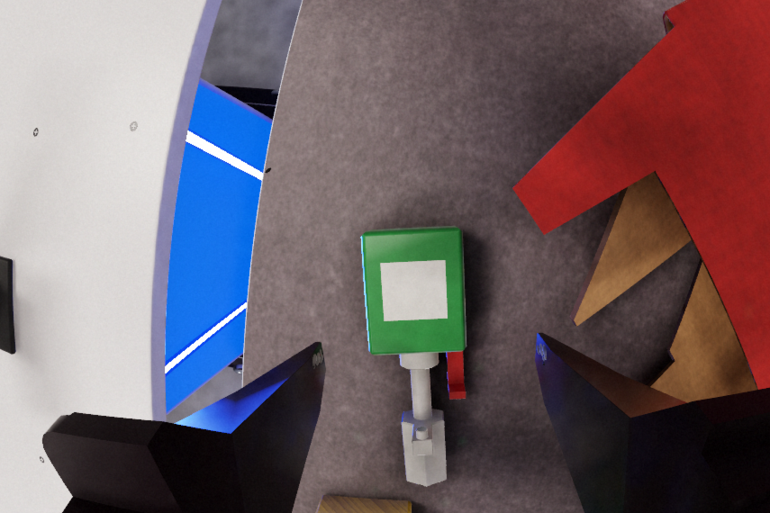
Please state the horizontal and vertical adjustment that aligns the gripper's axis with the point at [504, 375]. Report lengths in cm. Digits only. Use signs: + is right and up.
(3.4, -4.1)

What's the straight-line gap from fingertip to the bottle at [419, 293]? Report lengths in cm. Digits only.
3.6

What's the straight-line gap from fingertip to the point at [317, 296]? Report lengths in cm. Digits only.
7.6

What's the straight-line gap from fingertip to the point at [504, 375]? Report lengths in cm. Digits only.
7.2

